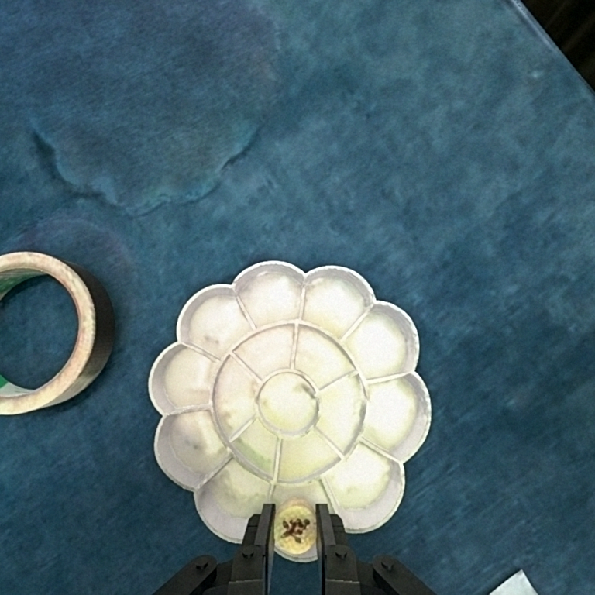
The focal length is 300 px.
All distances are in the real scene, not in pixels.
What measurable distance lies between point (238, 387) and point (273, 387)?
23 mm

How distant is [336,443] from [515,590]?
0.133 metres

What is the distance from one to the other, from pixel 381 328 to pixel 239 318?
0.309 ft

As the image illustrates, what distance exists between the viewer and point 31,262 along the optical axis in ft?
0.600

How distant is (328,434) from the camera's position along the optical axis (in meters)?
0.187

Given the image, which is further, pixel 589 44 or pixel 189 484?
pixel 589 44

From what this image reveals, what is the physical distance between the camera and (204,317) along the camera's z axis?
0.645 feet

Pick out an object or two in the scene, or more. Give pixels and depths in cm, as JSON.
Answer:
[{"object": "white flower shaped paint palette", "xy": [272, 355], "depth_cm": 19.3}, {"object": "masking tape roll", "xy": [97, 323], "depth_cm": 17.9}]

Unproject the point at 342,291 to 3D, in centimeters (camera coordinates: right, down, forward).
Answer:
(3.0, -0.4, 19.8)

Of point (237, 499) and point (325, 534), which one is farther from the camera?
point (237, 499)

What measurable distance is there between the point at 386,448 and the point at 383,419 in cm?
1.8

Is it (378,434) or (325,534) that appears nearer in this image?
(325,534)

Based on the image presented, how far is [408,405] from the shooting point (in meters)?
0.189

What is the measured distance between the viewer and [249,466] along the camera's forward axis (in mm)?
182

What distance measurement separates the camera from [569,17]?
0.275 metres

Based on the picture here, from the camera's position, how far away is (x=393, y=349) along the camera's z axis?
193 mm

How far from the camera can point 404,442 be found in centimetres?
18.3

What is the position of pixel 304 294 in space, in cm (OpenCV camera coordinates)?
(0.4, -0.2, 19.3)
